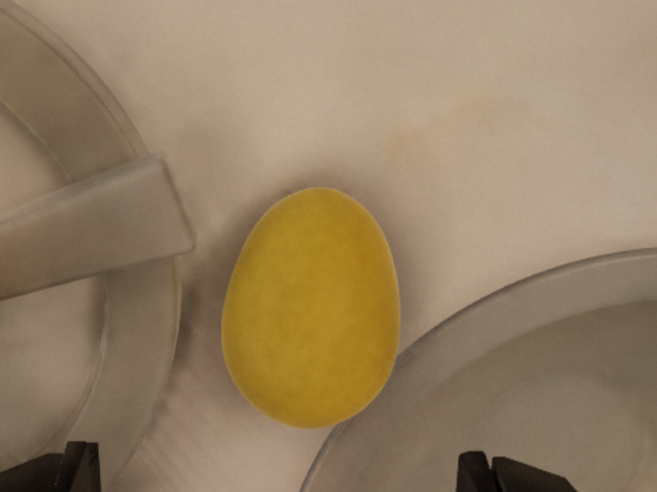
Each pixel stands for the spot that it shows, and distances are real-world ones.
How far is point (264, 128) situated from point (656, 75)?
2.95 inches

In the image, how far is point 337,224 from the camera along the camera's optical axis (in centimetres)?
19.0

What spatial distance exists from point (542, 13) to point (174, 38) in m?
0.068

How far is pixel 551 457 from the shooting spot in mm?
304

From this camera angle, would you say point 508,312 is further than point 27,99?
Yes

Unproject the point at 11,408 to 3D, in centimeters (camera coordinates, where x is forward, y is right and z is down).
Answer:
(21.9, -6.5, 3.3)

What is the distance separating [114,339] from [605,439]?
6.09 inches

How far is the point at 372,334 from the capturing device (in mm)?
190

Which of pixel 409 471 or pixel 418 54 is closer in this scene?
pixel 418 54

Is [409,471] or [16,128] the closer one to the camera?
[16,128]

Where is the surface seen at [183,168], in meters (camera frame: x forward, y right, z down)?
(0.209, -0.028, -0.015)

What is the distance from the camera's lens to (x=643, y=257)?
0.729 feet

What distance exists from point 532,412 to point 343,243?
13.0cm

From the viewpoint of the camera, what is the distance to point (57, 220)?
18.6cm

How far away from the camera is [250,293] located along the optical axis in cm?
19.1

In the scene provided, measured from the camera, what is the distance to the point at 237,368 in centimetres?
19.5

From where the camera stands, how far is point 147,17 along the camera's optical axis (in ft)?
0.654
